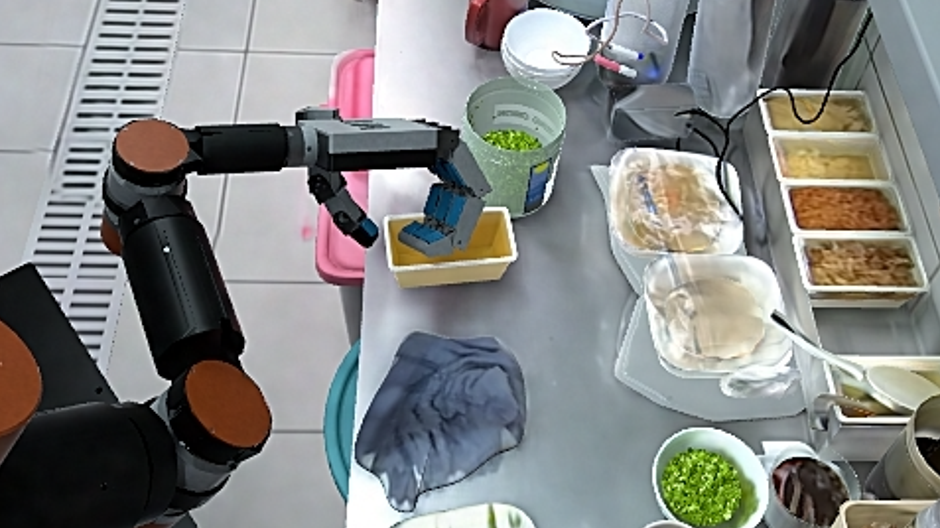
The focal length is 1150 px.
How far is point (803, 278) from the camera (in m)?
1.22
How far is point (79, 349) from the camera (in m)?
1.65
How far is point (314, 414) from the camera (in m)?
2.01
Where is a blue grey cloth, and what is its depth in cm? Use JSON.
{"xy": [454, 424], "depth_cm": 112.7}
